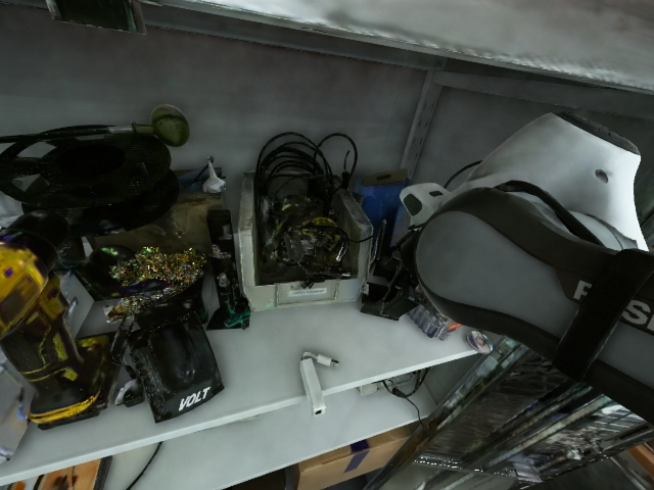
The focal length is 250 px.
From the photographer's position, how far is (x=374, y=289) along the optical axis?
0.502 metres

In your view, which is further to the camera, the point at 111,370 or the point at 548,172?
the point at 111,370

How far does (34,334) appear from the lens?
240mm

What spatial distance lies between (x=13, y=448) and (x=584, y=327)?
19.78 inches

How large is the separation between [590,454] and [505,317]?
907 millimetres

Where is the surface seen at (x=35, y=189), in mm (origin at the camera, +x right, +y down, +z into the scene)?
(-427, -81, 364)

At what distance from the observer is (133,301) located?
1.075 ft

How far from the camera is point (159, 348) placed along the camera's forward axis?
1.066 feet

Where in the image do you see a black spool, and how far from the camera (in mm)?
(139,169), 369 mm

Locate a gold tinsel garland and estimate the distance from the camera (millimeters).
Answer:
(148, 297), 336 millimeters

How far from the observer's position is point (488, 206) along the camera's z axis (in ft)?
0.513

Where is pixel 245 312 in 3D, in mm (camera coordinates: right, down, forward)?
(-129, 108, 395)

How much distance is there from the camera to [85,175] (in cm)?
38.8

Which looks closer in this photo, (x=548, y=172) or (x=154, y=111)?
(x=548, y=172)

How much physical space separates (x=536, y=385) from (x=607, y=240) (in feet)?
1.509

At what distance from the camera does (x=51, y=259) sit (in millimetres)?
254

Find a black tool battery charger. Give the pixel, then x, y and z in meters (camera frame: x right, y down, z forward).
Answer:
(167, 357), at (-0.212, 0.150, 0.330)

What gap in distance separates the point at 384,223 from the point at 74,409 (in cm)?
50.9

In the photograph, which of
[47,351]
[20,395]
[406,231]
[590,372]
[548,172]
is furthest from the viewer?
[406,231]

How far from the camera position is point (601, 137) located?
17.9 centimetres
